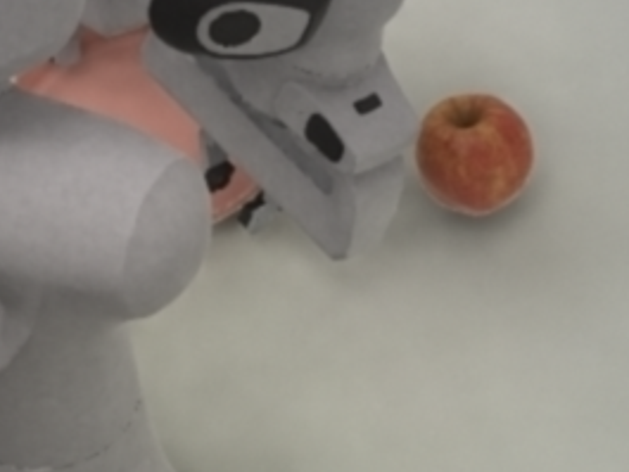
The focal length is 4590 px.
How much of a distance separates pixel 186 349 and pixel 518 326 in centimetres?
21.1

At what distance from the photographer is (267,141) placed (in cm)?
289.2

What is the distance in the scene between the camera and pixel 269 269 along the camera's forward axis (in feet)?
9.68

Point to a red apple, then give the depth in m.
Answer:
[483, 134], 2.909 m

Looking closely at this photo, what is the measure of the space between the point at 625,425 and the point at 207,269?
302 millimetres

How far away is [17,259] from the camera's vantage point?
2511 millimetres

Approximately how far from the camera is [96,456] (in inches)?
105.57

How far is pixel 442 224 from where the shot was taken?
2960 mm

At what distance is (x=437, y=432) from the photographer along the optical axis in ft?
9.35

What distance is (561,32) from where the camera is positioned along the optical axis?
3057 millimetres

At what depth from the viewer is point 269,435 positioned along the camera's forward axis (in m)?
2.86

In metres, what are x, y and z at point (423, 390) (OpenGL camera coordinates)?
(0.068, -0.096, -2.872)

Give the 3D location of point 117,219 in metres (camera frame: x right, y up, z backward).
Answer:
(-0.107, 0.009, -2.486)
